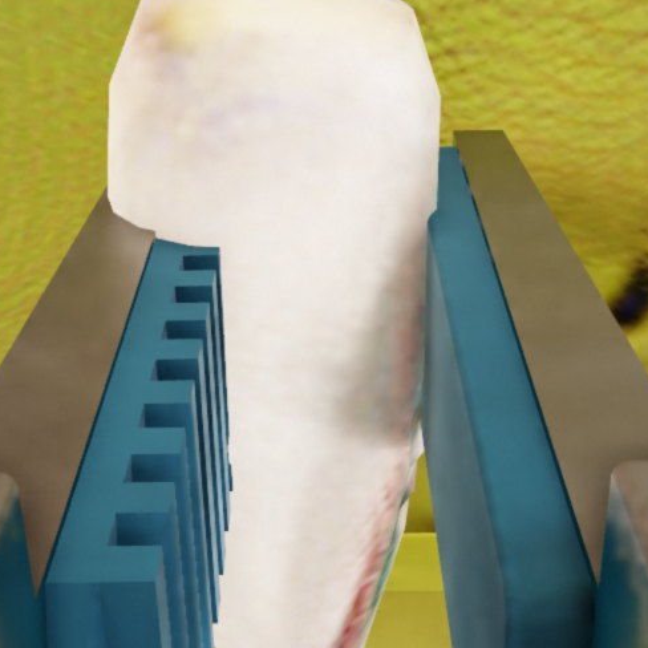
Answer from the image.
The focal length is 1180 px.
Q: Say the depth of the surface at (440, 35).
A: around 147 mm
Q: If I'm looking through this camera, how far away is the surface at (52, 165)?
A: around 168 mm
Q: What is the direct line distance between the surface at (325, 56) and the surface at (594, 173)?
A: around 118 mm
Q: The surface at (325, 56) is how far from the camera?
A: around 65 mm
